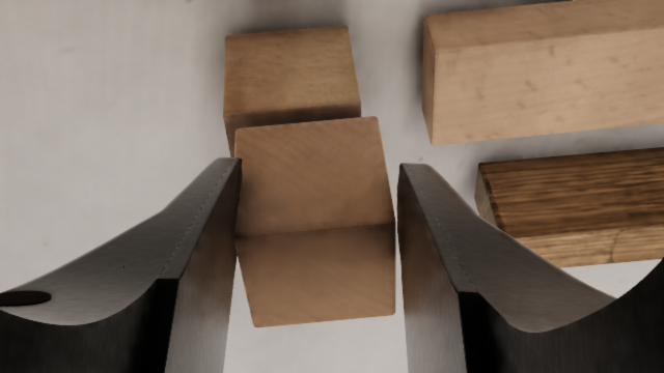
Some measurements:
Find the depth of the wood cube at [298, 271]. I need it in centimeters. Tell me briefly. Answer: It's roughly 15 cm from the lens.
The spot at [639, 65] — depth in centimeters? Tell me briefly. Answer: I'd estimate 19 cm.
Can you estimate how far the wood cube at [298, 271] is from the spot at [258, 108] in centimeters? Tell me briefly. Answer: Approximately 4 cm.
how far is the spot at [334, 269] from the spot at [189, 101] in real life
I need it in centimeters. Tell me briefly. Answer: Approximately 8 cm.
How far is the spot at [334, 269] from where the picture was taken in centimeters? Tell me briefly. Answer: About 15 cm from the camera.
I'm wondering how far the spot at [514, 3] is from the spot at [119, 273]. I need it in centimeters. Tell me briefly. Answer: My estimate is 13 cm.
Less than 48 cm from the camera: is that where the spot at [189, 101] is? Reply YES or NO. Answer: YES.
Can you tell me which is farther away, the spot at [258, 108] or the spot at [398, 264]? Tell me briefly. Answer: The spot at [398, 264] is the more distant one.
